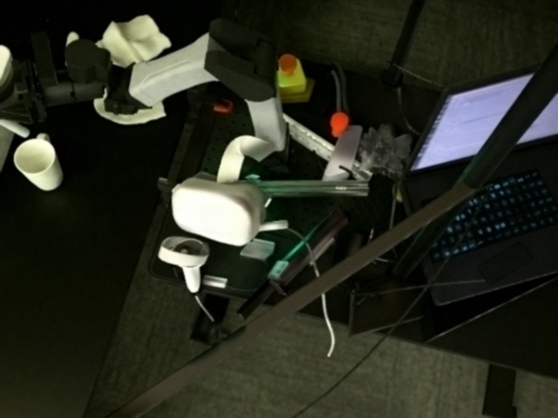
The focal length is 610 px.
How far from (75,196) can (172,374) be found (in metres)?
0.72

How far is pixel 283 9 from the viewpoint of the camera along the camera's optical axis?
2.47 m

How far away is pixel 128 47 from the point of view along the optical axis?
1440mm

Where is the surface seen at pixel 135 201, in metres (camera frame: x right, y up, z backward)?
(-0.316, 0.016, -1.337)

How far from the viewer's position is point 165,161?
1.38 m

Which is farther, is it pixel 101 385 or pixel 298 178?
pixel 101 385

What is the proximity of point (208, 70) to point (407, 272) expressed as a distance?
0.54 metres

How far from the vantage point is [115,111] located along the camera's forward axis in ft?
3.54

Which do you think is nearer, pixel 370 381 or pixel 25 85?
pixel 25 85

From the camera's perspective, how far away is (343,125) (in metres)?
1.26

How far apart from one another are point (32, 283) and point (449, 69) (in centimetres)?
180.4

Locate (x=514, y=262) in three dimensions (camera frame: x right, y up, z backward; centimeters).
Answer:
(45.3, -10.3, -116.7)

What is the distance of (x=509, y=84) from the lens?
3.423ft

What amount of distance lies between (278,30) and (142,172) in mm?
1278

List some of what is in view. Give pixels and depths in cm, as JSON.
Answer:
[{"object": "white vr headset", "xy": [197, 198], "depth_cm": 104.6}, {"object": "white cup", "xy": [37, 166], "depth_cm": 132.7}, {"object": "white vr controller", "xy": [193, 252], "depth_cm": 113.1}]

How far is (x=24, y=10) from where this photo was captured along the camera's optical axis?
150.8cm

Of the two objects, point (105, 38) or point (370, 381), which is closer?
point (105, 38)

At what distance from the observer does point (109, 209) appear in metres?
1.33
